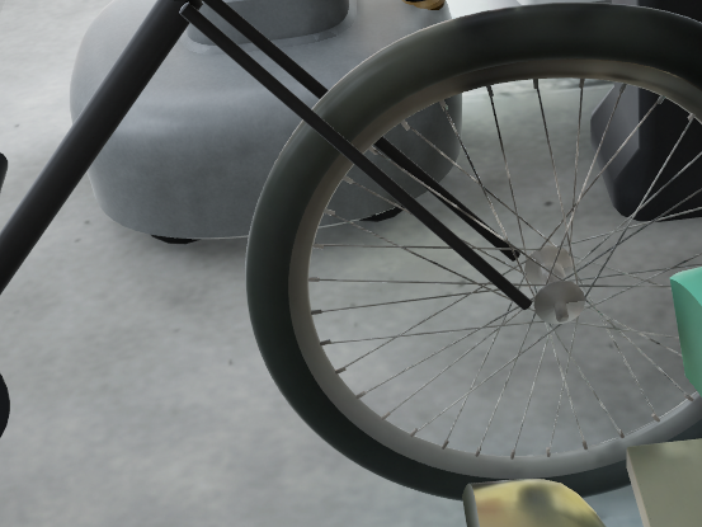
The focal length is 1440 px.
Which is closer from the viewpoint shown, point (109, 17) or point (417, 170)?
point (417, 170)

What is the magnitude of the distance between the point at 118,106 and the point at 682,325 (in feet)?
1.71

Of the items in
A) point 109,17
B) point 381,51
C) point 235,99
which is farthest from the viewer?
point 109,17

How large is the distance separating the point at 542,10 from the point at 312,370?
42.6cm

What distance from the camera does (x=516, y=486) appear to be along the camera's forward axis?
1.05m

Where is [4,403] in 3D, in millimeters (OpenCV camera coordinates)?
(-340, 137, 1398)

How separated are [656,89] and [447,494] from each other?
499 mm

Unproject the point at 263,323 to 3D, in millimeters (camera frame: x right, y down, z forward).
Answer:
(-84, 57, 1378)

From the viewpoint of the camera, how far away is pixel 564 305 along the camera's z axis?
53.16 inches

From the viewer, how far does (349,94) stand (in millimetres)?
1245

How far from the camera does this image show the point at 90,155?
1283 millimetres

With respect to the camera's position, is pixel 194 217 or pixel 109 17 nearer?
pixel 194 217

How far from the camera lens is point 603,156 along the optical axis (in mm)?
2073

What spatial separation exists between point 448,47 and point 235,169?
0.73 metres

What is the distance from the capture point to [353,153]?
4.141ft

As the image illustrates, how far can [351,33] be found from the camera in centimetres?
199.3

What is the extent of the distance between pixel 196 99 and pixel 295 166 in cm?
65.7

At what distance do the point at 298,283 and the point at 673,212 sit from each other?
0.79 meters

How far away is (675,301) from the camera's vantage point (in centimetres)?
105.4

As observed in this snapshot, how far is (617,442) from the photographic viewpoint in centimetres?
151.7

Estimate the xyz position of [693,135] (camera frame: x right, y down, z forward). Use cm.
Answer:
(46.2, -17.2, 195.5)

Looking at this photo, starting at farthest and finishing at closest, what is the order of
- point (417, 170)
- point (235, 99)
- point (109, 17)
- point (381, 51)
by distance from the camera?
point (109, 17), point (235, 99), point (417, 170), point (381, 51)

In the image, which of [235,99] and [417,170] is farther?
[235,99]
